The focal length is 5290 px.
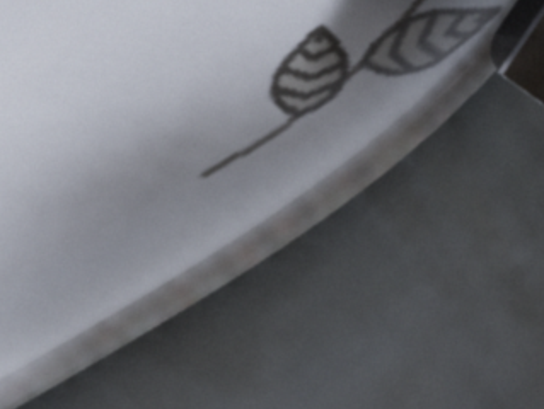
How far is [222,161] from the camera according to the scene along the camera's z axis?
560mm

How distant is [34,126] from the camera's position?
0.575 metres

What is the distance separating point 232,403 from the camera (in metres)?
0.571

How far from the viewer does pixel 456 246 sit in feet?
1.899

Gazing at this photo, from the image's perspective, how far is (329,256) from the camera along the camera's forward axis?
22.81 inches

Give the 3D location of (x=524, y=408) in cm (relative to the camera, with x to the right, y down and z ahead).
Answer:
(2.7, 2.2, 56.9)

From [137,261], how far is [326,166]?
0.073 ft

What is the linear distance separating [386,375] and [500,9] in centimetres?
4.4

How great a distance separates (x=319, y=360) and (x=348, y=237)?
1.5 centimetres

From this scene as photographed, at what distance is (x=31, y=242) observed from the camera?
561mm

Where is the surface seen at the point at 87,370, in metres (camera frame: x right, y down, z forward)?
(-0.020, 0.018, 0.573)

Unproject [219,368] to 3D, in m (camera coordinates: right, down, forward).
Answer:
(-0.006, 0.018, 0.573)

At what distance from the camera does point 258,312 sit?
57.6 centimetres

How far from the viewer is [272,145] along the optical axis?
55.9 cm

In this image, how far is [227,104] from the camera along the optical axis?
1.861 feet
